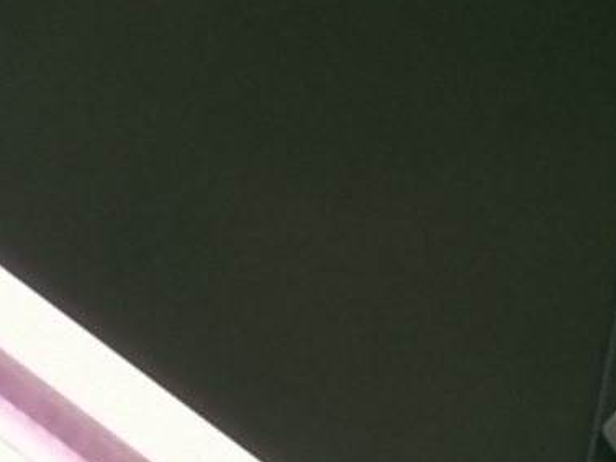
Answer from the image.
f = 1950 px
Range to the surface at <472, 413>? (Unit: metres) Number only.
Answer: 1.27
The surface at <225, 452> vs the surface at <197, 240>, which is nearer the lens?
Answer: surface at <225, 452>
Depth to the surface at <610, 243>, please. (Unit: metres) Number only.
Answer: 1.34
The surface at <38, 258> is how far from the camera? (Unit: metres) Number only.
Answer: 1.25
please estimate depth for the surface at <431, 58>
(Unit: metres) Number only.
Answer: 1.38
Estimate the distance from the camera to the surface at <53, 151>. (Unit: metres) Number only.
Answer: 1.28
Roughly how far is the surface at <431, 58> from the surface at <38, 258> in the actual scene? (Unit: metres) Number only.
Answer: 0.32
